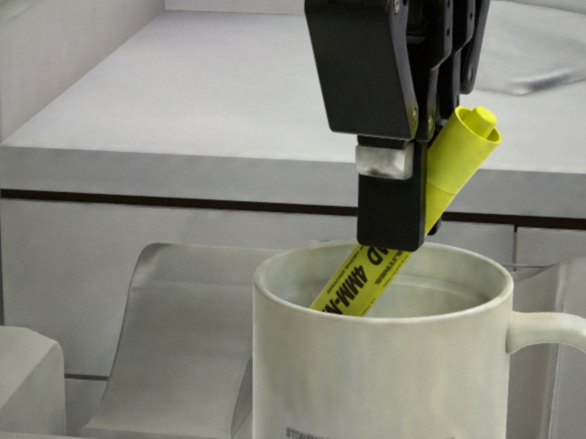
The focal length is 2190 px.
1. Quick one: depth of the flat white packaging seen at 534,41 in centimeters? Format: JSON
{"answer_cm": 218}
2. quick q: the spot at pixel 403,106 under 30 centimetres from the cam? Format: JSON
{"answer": false}
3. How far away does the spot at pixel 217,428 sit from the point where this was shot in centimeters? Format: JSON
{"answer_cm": 104}
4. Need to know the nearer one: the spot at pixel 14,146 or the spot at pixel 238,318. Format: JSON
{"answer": "spot at pixel 238,318"}
